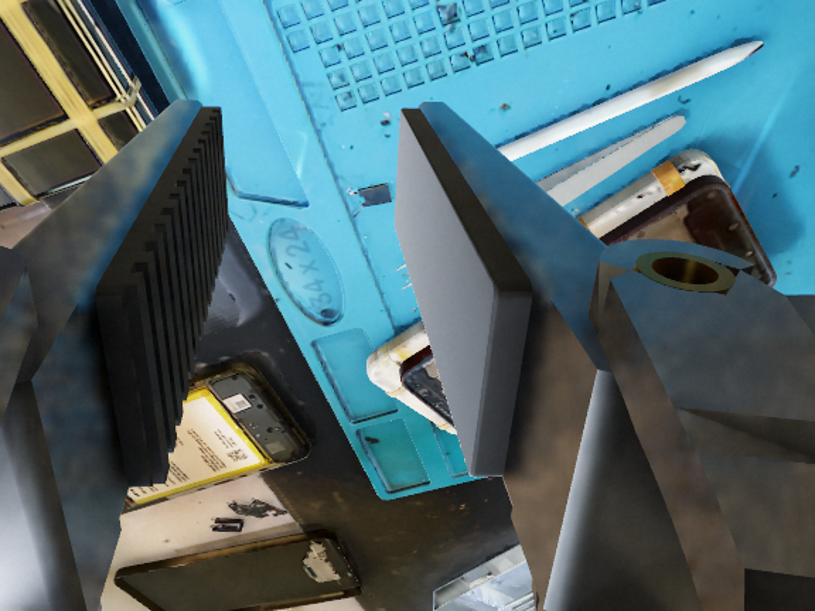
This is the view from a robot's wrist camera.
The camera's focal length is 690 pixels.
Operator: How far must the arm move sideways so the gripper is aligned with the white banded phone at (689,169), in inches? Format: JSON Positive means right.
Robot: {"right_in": 5.4}
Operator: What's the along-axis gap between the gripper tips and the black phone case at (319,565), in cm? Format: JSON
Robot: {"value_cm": 19.7}
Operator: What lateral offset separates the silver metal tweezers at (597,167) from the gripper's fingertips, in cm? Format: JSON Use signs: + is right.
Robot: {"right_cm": 10.5}
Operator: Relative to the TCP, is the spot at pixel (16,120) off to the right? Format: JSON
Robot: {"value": false}
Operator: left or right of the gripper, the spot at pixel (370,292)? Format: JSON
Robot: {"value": "right"}
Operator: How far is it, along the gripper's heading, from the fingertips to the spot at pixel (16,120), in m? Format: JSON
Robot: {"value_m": 0.118}
